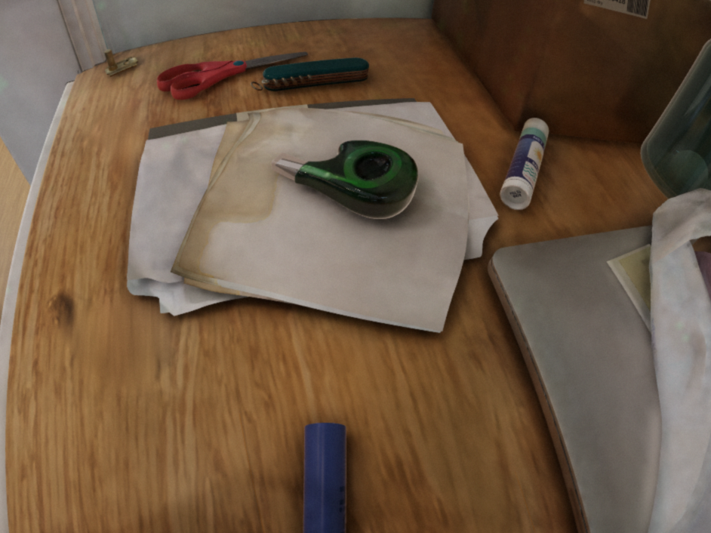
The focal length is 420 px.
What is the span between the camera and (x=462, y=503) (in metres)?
0.172

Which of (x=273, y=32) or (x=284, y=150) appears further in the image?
(x=273, y=32)

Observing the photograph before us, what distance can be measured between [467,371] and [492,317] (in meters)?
0.037

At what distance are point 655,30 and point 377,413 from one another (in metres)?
0.348

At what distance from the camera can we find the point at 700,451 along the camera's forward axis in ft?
0.501

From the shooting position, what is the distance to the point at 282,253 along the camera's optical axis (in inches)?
8.87

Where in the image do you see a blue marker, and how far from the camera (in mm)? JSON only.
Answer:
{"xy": [319, 469], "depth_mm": 159}

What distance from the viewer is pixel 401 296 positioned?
0.721ft

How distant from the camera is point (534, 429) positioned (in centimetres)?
19.5

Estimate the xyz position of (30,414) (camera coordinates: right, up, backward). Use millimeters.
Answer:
(-171, -77, -166)

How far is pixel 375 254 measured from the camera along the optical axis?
9.11 inches

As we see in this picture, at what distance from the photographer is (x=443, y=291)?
0.223 metres

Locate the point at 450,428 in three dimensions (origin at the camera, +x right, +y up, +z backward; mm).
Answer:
(48, -78, -192)

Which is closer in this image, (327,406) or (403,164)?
(327,406)

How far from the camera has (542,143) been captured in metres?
0.291

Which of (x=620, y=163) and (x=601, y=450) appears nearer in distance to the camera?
(x=601, y=450)

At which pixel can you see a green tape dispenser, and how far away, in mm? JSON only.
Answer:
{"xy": [362, 167], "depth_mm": 245}

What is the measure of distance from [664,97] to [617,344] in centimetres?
26.0

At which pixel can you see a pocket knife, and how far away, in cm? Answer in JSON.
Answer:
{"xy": [278, 75], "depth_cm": 31.2}

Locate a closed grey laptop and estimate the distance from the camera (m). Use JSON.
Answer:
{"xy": [603, 278], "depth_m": 0.232}

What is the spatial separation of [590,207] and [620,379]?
0.474ft
